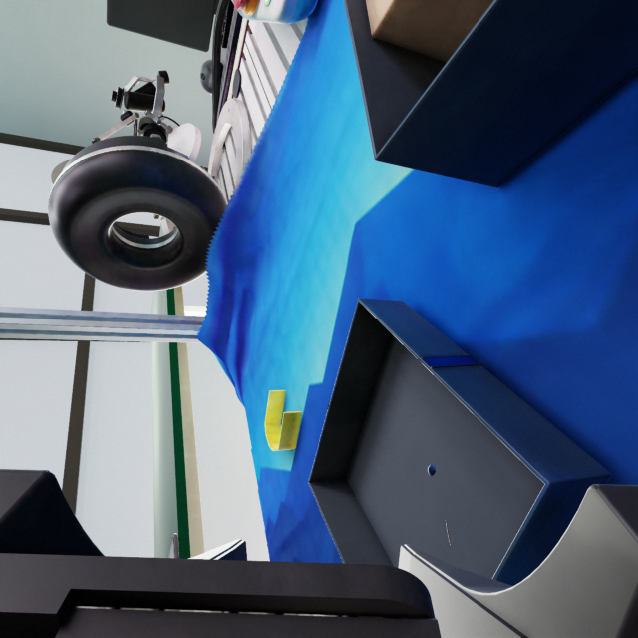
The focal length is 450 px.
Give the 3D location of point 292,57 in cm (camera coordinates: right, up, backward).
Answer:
(-3.1, 30.0, -51.9)

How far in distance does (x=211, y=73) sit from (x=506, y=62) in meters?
0.828

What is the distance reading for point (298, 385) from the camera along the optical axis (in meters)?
0.461

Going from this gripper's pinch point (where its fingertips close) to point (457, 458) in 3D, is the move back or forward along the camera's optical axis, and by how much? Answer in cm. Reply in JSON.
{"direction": "forward", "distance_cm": 8.7}

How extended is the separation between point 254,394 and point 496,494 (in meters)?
0.428

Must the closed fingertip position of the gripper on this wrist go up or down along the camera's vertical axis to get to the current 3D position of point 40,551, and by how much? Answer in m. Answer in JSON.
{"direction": "up", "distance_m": 0.052}

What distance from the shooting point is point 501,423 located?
0.178 meters

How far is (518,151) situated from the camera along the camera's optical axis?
7.95 inches

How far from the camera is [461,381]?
20.4 cm

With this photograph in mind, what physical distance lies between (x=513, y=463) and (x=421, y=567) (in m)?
0.106

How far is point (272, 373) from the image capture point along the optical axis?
538mm

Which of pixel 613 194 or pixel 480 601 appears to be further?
pixel 613 194

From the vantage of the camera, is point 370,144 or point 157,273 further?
point 157,273

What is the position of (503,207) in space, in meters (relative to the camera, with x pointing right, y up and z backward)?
(0.091, 0.055, -0.224)

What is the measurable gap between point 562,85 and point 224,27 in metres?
0.786

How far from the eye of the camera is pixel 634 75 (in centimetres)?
16.8

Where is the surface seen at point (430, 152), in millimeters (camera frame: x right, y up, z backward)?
(49, 72, -196)

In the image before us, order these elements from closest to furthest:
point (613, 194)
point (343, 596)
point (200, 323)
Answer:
1. point (343, 596)
2. point (613, 194)
3. point (200, 323)

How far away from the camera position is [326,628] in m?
0.035

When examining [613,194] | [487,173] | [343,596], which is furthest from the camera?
[487,173]

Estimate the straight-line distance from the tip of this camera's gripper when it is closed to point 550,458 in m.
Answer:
0.088

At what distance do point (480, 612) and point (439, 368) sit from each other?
0.140m

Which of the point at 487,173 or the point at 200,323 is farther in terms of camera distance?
the point at 200,323

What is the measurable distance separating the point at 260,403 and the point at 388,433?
1.004 feet

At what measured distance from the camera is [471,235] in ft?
0.799

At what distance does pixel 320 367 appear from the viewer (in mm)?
415

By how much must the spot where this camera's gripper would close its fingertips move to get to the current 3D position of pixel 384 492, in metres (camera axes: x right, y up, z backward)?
(0.042, -0.037, -0.149)
